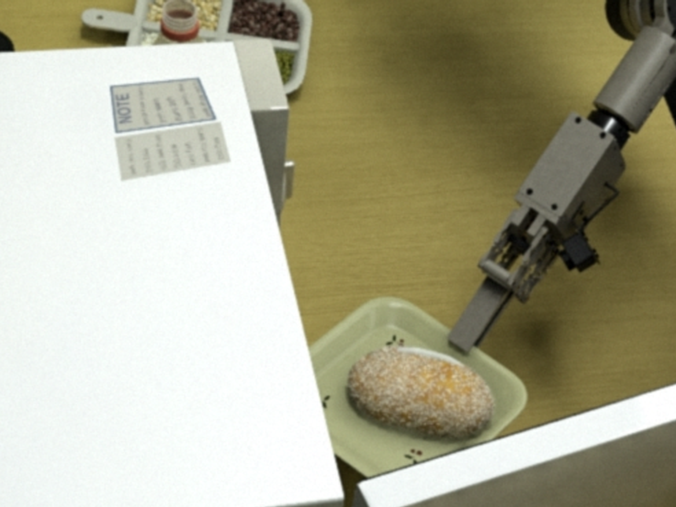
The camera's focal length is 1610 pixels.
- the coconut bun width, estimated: 2.5 inches.
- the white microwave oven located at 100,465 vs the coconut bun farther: The coconut bun.
